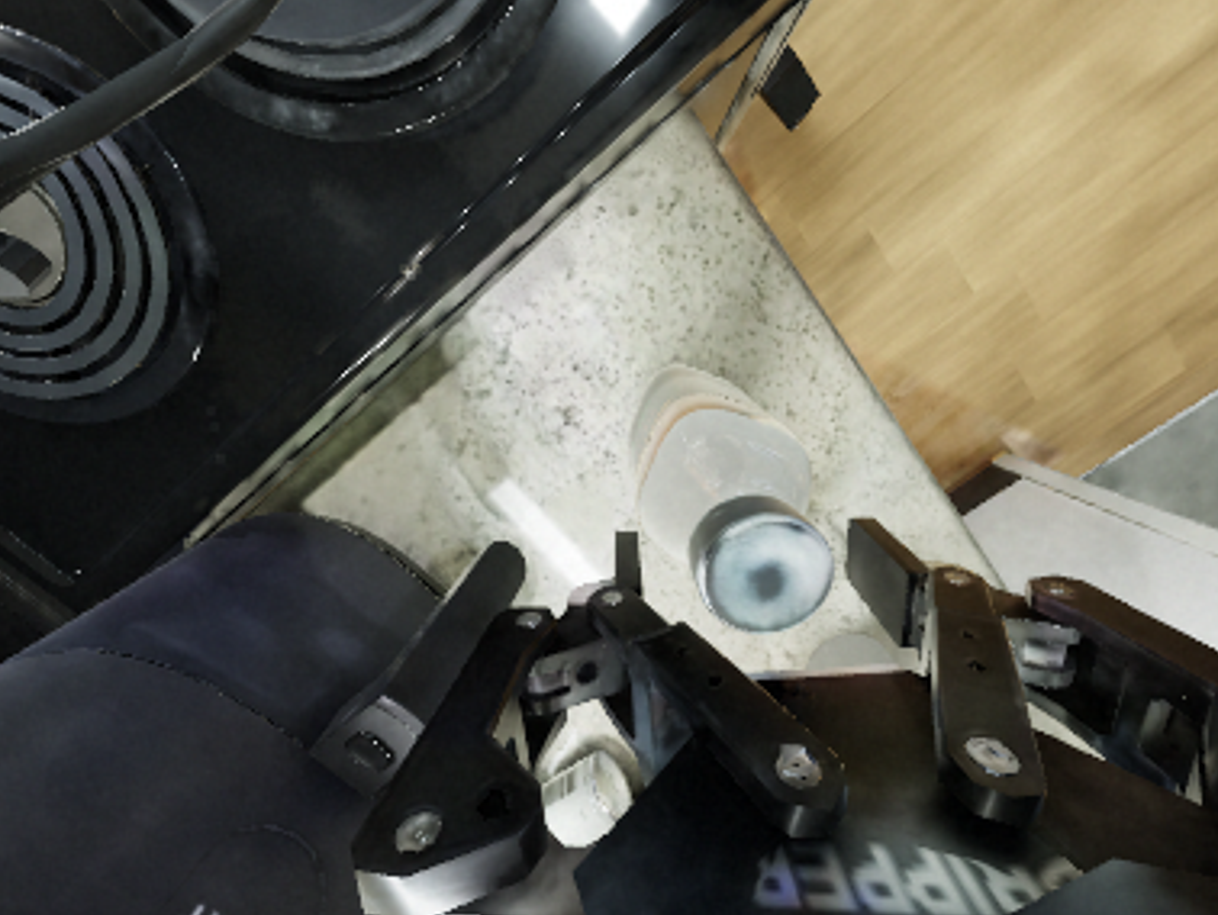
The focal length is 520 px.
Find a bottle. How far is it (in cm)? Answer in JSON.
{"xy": [681, 478], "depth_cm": 18.1}
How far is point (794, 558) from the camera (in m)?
0.14
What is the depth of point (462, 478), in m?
0.35
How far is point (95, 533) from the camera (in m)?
0.30
